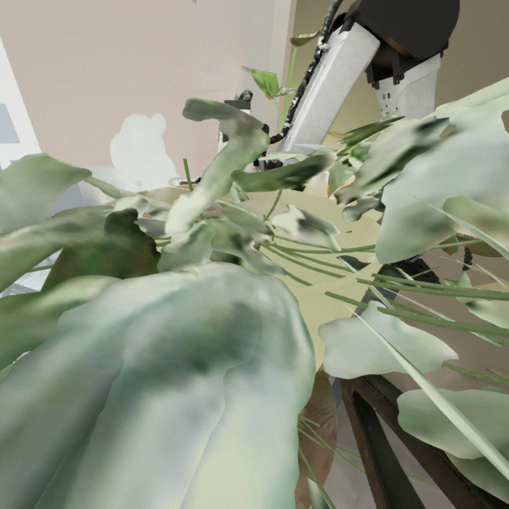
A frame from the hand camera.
Operator: How far past the fingertips, in the pointing direction, is the surface at <249, 227>, in inches? Format: JSON
Robot: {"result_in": 0.4}
Operator: How far above or below the gripper's pointing line is the surface at <353, 159> in the wrist camera image, in inches? Format: JSON Use signs: + is up.
Robot: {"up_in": 3.1}
Operator: How far across, left or right, is the surface at <249, 227> from the jaws, in inches? Format: JSON Positive means left.
Robot: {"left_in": -0.2}
Operator: Give me the fingertip distance to the surface at <401, 22>. Report lengths in inches. Format: JSON
Robot: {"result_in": 15.9}
Operator: Work out how far the surface at <353, 159> is from the camera's viewpoint. Report lengths in inches. Format: JSON
Robot: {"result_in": 3.9}
Operator: Would you need to slide right to line up with the surface at <353, 159>? Format: JSON
Robot: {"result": true}
